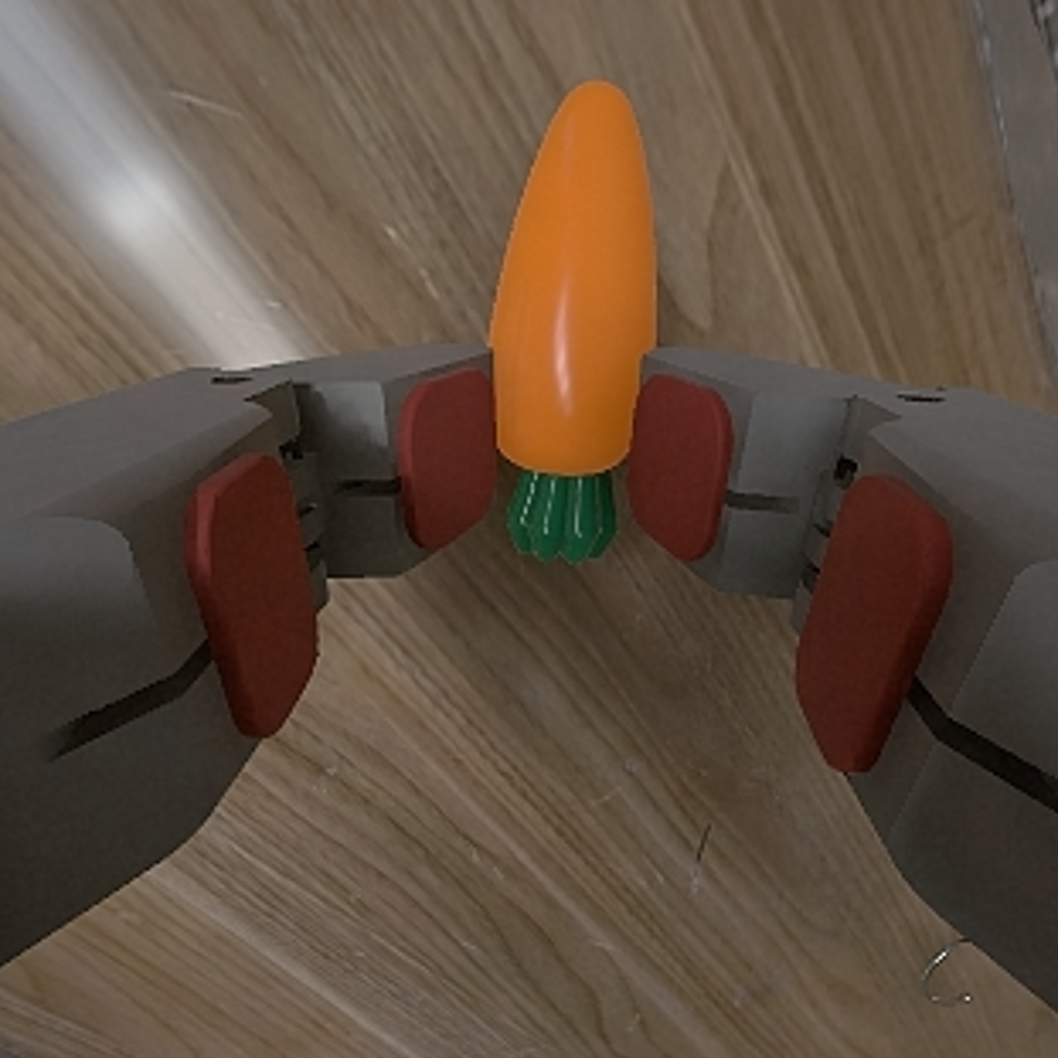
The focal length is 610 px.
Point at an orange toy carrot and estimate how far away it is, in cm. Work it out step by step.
Position in the image: (580, 355)
Opposite edges: (493, 305), (655, 337)
Apparent span = √((655 - 493)² + (337 - 305)²) = 165 px
True span ≈ 3.3 cm
Depth = focal length × true span / apparent span = 610 × 3.3 / 165 = 12.2 cm
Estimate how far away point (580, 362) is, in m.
0.12
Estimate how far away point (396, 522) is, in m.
0.11
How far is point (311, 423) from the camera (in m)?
0.10
